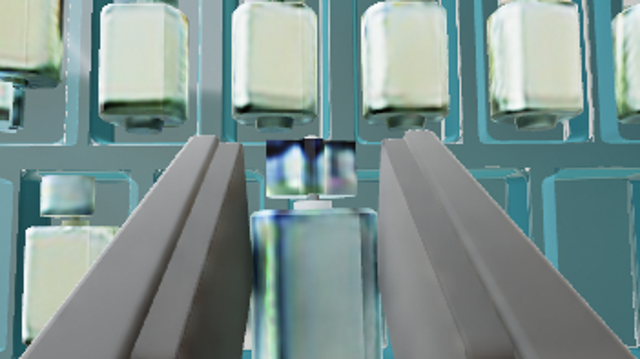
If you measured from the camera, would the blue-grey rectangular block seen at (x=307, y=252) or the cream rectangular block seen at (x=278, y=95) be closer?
The blue-grey rectangular block, by the look of it.
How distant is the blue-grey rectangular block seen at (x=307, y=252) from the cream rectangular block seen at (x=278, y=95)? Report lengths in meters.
roughly 0.051 m
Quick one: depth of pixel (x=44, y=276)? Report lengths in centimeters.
Looks like 10.9 cm.
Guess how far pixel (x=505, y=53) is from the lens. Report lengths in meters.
Approximately 0.118 m.
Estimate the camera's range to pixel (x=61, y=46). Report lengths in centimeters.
I'd say 12.3 cm.
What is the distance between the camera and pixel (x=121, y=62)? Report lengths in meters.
0.114 m from the camera.
